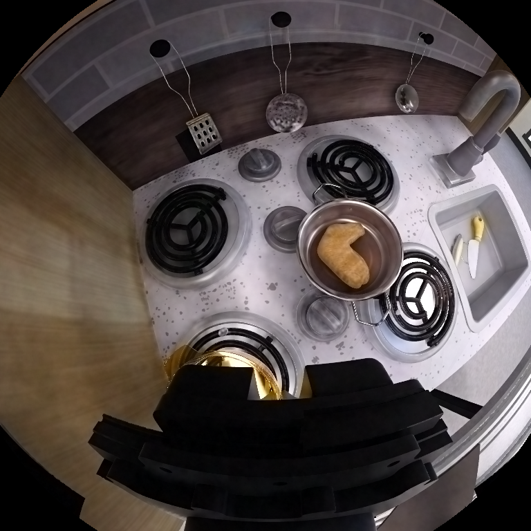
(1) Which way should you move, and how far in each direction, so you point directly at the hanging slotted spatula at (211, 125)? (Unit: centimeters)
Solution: Left 7.2cm, then up 22.2cm
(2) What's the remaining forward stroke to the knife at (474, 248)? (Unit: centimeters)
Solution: About 16.2cm
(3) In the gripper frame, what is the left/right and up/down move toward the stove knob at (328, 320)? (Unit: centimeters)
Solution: Right 4.5cm, then up 3.4cm
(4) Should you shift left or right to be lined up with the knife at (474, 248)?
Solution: Right
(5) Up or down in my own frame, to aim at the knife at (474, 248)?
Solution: Up
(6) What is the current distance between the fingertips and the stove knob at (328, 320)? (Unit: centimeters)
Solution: About 7.7cm
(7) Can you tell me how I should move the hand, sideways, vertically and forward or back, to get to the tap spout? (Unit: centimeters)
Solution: Right 27.4cm, then up 25.2cm, then forward 10.0cm
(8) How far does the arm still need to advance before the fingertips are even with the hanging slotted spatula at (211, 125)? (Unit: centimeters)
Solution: About 12.5cm
